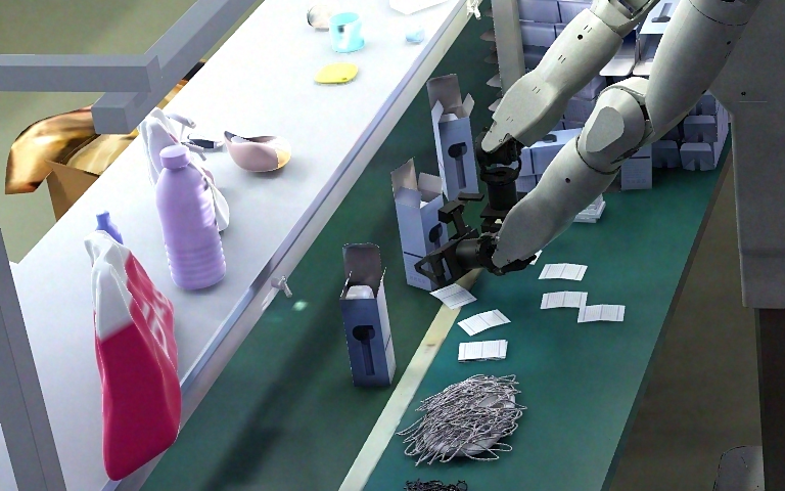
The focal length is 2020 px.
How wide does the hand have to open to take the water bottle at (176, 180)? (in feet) ~0.3 feet
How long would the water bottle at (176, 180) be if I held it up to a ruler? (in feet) ~0.7 feet
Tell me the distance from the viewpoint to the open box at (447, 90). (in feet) ~13.8 feet
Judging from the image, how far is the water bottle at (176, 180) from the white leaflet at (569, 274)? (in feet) ~3.8 feet
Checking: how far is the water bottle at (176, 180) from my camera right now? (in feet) ~9.6 feet
